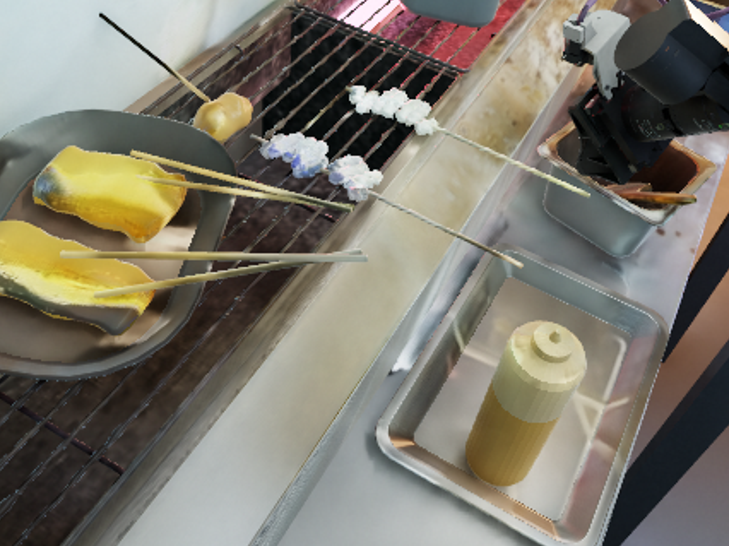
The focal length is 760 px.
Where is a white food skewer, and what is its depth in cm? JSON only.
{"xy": [308, 165], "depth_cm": 63.9}
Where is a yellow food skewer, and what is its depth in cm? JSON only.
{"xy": [88, 298], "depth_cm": 51.2}
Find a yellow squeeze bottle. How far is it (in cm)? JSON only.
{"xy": [521, 415], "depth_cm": 62.1}
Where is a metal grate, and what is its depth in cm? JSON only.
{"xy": [74, 536], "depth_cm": 42.4}
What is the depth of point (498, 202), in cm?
99.1
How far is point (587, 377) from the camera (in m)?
0.817
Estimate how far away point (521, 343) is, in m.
0.603
